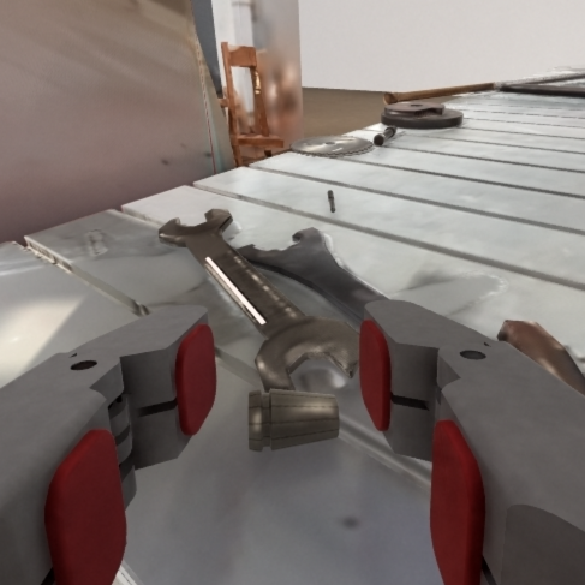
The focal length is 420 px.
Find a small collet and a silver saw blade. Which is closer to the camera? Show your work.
Small collet: at (273, 428), depth ≈ 15.0 cm
Silver saw blade: at (303, 145), depth ≈ 59.1 cm
Comparison: 15.0 < 59.1
Closer: small collet
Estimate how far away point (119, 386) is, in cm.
10.3
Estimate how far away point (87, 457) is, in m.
0.073
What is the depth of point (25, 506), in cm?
6.1
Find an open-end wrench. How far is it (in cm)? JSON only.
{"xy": [233, 278], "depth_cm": 26.1}
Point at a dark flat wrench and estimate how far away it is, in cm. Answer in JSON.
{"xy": [345, 287], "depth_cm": 25.4}
